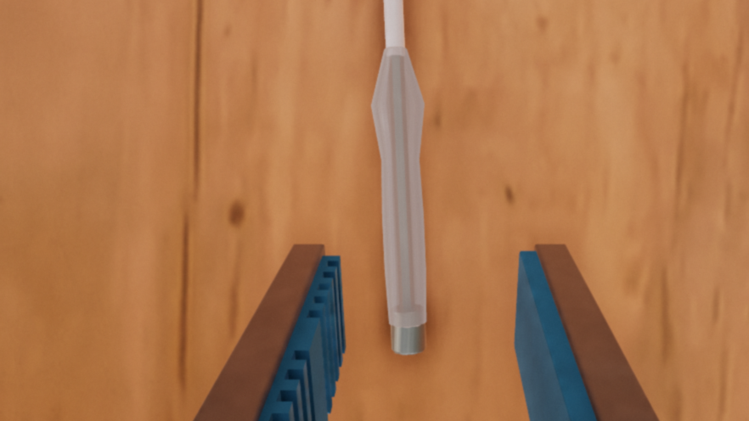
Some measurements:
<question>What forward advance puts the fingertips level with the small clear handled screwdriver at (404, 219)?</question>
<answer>3.4 cm</answer>
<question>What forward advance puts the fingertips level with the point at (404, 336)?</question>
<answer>2.6 cm</answer>
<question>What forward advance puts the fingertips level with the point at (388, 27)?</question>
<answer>5.1 cm</answer>
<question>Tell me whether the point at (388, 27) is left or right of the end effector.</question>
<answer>Left</answer>
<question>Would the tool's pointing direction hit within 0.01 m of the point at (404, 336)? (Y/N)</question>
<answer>N</answer>
